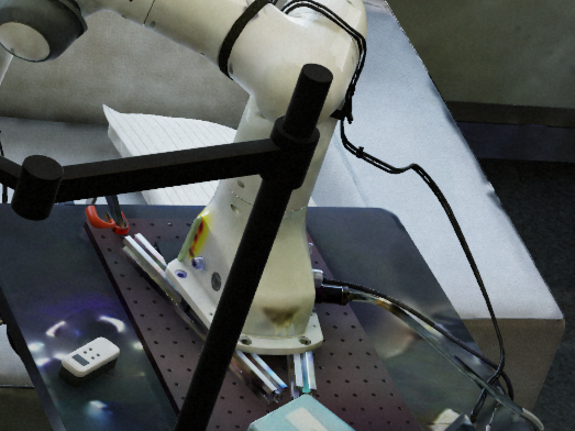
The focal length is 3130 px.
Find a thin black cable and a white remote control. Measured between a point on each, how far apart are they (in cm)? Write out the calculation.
Thin black cable: at (454, 339), depth ≈ 392.3 cm
White remote control: at (86, 366), depth ≈ 366.7 cm
Offset across the image ≈ 45.6 cm
Depth offset = 392.3 - 366.7 = 25.6 cm
Straight-line distance = √(offset across the image² + depth offset²) = √(45.6² + 25.6²) = 52.3 cm
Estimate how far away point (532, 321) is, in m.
4.512
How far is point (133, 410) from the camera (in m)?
3.668
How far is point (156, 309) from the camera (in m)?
3.824
